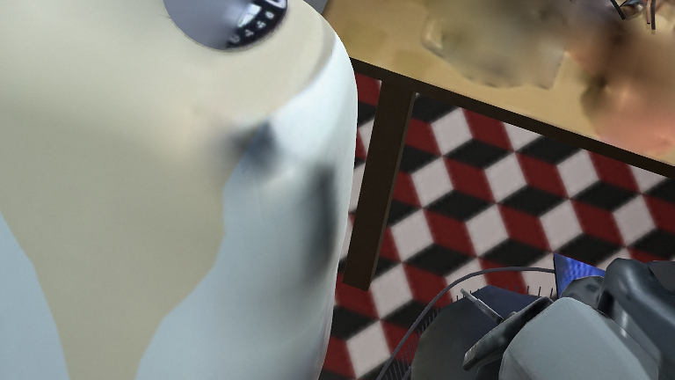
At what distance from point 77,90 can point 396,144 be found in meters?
0.719

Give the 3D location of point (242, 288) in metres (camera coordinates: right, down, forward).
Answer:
(-0.091, 0.094, 1.599)

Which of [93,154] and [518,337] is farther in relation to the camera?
[518,337]

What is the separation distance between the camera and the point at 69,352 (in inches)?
70.81

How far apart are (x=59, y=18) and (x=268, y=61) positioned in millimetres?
191

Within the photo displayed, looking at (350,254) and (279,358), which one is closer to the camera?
(279,358)

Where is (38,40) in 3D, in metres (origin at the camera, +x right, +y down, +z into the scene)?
(-0.266, -0.133, 1.500)

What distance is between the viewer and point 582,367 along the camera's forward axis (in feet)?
5.473

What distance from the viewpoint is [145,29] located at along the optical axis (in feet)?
4.935

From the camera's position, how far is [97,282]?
1665 millimetres

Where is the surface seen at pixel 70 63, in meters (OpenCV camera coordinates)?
(-0.235, -0.111, 1.485)

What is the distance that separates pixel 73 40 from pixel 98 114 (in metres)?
0.074

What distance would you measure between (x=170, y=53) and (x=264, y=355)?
1.232ft

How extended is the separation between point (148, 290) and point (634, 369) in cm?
48.6

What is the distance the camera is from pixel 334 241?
5.430 ft

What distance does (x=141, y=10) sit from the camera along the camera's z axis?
4.990 feet

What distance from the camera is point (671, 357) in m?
1.709

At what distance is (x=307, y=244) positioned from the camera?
1.594m

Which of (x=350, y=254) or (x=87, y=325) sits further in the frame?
(x=350, y=254)

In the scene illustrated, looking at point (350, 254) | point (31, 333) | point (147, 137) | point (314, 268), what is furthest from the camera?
point (350, 254)

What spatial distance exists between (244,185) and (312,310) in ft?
0.841

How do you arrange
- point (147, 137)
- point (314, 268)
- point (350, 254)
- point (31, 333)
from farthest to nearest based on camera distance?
point (350, 254), point (31, 333), point (314, 268), point (147, 137)

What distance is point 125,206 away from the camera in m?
1.526
